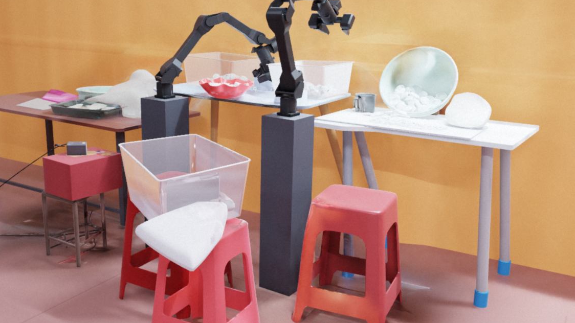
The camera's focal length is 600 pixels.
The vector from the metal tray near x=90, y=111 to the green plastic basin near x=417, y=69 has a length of 156cm.
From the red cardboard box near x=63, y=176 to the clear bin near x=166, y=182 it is 92cm.
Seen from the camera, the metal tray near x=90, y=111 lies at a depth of 292cm.
